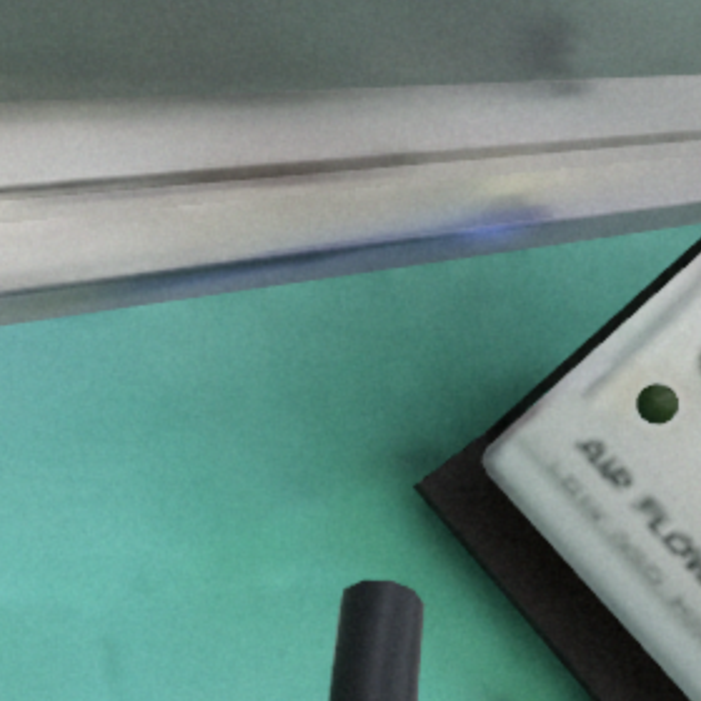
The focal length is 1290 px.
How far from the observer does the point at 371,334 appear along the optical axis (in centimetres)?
32.9

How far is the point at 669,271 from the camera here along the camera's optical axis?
27.8cm

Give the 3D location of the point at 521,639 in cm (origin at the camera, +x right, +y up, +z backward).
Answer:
(3.9, -6.7, -29.7)

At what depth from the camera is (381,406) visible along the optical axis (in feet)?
1.040

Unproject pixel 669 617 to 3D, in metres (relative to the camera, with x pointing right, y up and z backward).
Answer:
(0.065, -0.055, -0.267)

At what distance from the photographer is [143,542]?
0.262 m

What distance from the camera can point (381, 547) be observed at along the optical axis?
29.2 cm

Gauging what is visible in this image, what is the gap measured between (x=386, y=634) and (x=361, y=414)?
0.635ft

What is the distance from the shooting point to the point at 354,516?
293 mm

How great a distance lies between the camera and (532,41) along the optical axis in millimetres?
455

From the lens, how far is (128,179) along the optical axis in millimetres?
292

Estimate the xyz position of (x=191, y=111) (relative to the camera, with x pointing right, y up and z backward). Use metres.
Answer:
(-0.038, 0.057, -0.313)

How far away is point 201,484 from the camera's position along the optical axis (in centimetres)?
27.7
